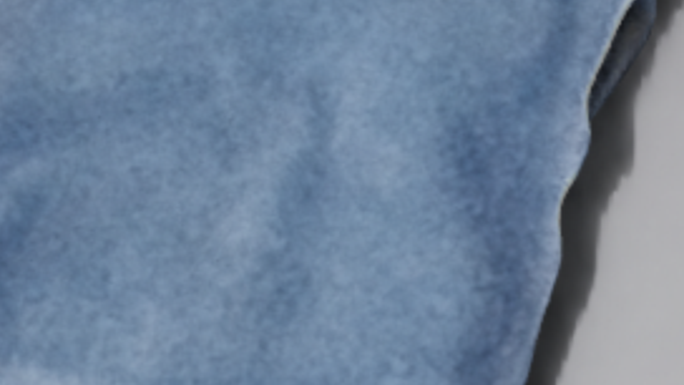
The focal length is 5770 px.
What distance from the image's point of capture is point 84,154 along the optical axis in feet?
4.23

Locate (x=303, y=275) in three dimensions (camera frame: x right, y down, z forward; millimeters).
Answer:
(-9, 18, 1277)

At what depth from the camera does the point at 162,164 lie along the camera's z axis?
1289mm

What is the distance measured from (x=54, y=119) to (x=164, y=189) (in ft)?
0.10

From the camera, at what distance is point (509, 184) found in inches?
50.47

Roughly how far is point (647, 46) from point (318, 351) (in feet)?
0.37

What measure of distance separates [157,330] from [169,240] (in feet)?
0.07

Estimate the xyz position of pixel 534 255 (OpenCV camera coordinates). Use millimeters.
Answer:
(42, 14, 1276)

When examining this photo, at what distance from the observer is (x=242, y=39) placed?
130.1 cm

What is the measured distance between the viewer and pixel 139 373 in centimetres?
126.8

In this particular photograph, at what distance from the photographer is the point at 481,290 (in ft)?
4.18

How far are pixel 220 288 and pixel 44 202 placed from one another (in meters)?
0.05

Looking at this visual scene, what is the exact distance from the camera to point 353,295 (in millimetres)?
1274

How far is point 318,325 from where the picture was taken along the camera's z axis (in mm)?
1271
